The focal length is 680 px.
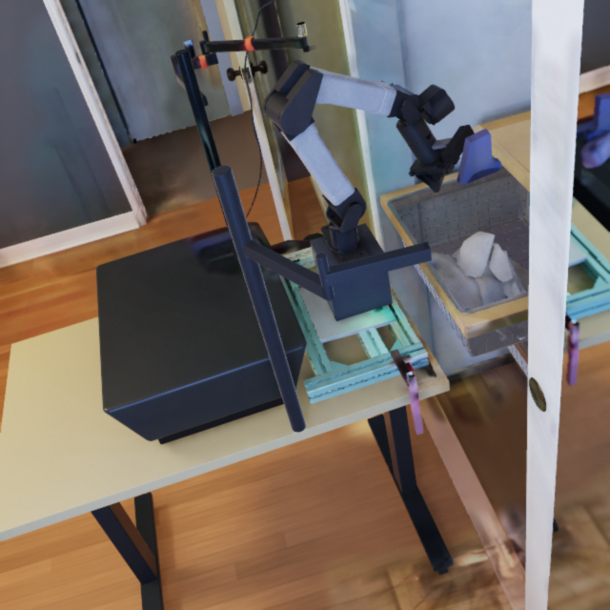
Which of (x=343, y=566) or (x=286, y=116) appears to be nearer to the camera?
(x=286, y=116)

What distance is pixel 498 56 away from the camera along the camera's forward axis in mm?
1804

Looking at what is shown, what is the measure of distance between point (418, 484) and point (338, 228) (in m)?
1.114

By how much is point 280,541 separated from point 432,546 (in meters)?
0.494

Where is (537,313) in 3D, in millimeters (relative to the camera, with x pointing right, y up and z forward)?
(376, -13, 1098)

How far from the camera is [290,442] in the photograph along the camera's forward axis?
1434 mm

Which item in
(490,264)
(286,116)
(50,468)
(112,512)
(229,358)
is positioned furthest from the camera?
(112,512)

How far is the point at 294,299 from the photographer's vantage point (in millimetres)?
1707

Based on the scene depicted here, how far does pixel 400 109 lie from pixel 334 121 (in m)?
1.071

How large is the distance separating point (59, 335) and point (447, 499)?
1292mm

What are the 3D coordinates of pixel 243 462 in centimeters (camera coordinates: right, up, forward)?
(-22.2, -56.9, 244.6)

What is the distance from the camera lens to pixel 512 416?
236.7 centimetres

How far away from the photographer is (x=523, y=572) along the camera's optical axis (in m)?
1.946

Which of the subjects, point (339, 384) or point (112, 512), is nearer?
point (339, 384)

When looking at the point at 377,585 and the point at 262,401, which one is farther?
the point at 377,585

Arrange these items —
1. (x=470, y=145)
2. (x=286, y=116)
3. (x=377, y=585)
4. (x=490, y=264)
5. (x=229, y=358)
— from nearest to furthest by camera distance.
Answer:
1. (x=470, y=145)
2. (x=286, y=116)
3. (x=229, y=358)
4. (x=490, y=264)
5. (x=377, y=585)

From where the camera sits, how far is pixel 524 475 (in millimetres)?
2188

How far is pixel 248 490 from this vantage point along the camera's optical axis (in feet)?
7.718

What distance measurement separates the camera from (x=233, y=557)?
2171mm

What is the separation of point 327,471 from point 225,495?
0.364 meters

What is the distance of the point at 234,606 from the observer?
80.54 inches

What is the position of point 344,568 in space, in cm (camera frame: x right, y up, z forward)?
(12.1, -80.4, 206.9)

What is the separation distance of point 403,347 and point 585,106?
2.636 feet
